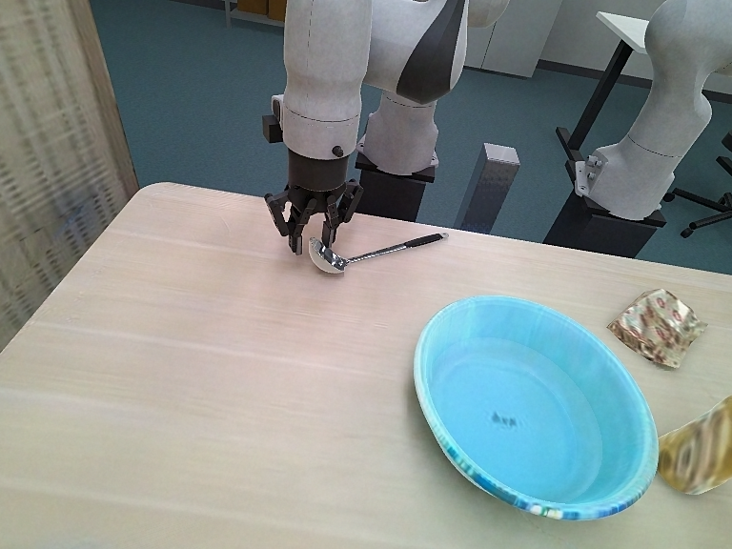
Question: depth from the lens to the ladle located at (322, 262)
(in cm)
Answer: 63 centimetres

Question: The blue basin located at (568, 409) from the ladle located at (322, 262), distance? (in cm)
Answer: 38 centimetres

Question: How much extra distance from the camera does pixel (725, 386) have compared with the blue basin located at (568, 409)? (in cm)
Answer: 10 centimetres

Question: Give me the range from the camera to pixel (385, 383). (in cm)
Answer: 55 centimetres

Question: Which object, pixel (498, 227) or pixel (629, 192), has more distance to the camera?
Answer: pixel (498, 227)

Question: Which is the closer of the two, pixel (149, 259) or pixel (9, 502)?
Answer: pixel (9, 502)

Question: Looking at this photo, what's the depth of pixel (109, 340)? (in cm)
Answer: 53 centimetres

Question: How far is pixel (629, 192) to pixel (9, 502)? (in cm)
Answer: 107 centimetres

